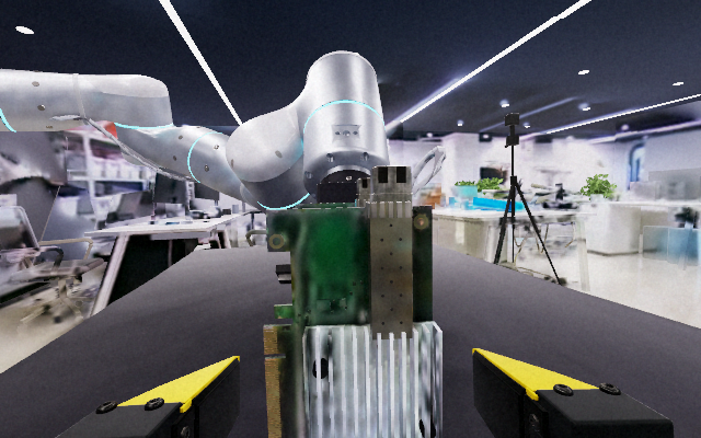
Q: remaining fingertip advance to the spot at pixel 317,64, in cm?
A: Close to 27.1 cm.
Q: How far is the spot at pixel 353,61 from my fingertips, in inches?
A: 14.6 in from the fingertips.
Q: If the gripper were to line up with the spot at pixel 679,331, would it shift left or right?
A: The spot at pixel 679,331? right.
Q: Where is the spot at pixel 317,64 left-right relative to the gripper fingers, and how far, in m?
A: Best guess: 0.041 m to the left.
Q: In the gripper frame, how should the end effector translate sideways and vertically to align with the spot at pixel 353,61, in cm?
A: Move 0.5 cm to the right and 26.9 cm up.
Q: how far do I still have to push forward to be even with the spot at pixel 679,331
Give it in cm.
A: Roughly 22.0 cm.
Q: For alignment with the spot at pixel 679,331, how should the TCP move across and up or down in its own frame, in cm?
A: The alignment correction needed for the spot at pixel 679,331 in gripper coordinates is 35.9 cm to the right and 5.1 cm down.
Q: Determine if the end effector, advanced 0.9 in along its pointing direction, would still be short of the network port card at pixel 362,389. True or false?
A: False
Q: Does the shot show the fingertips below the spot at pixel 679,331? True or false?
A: True.
